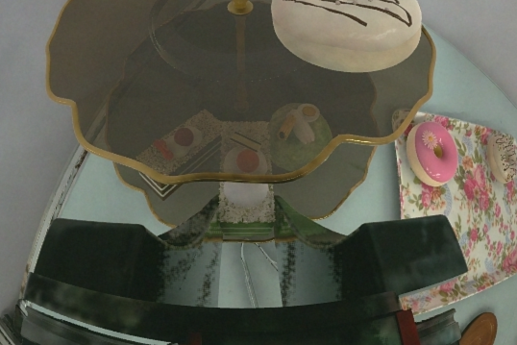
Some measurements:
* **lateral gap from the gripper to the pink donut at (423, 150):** Right 17.3 centimetres
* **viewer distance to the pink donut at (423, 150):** 19.2 centimetres
